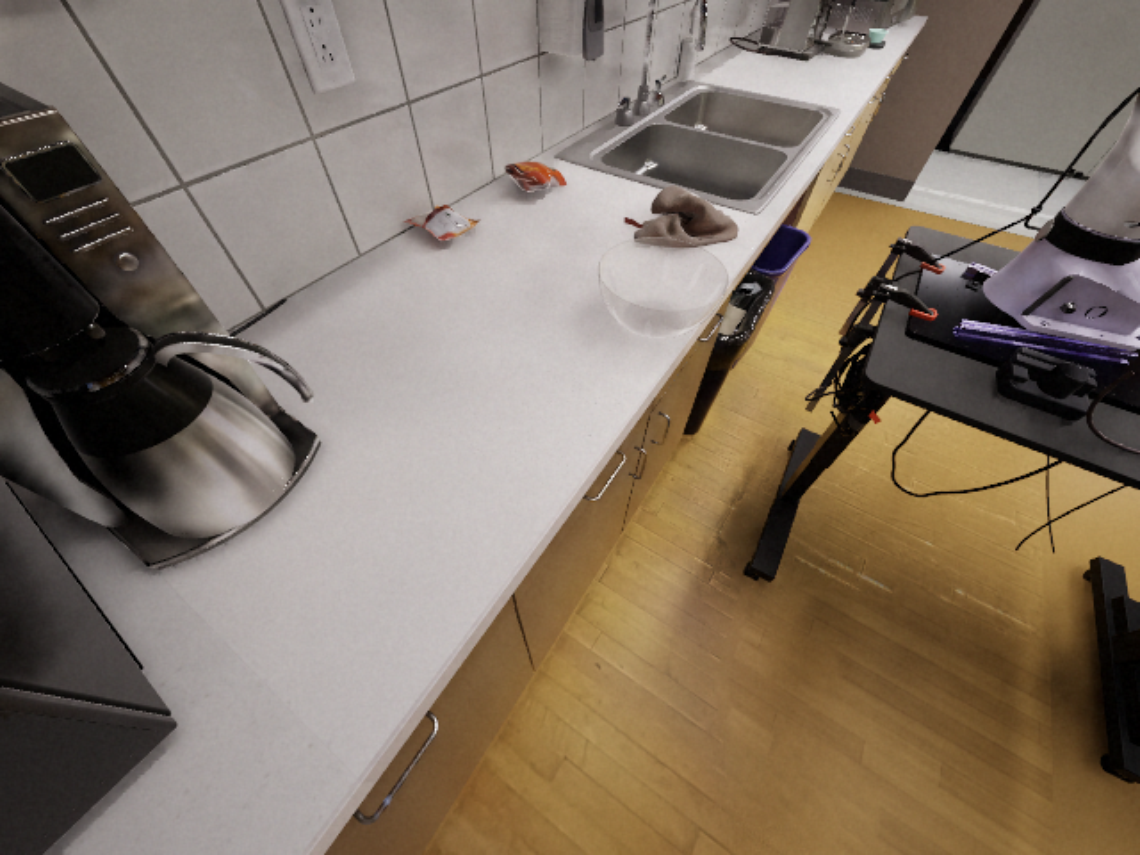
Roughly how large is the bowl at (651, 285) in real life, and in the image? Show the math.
Real span ~ 19.9 cm
Edges: (600, 287), (726, 287)
Apparent span = 726 - 600 = 126 px
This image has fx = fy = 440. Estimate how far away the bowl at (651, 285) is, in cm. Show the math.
Depth = focal length * real span / apparent span = 440 * 19.9 / 126 = 69.5 cm
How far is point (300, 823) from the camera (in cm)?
34.7
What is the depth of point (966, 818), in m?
1.01
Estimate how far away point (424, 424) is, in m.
0.60
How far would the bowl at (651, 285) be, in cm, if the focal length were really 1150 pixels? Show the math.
Depth = focal length * real span / apparent span = 1150 * 19.9 / 126 = 181.6 cm
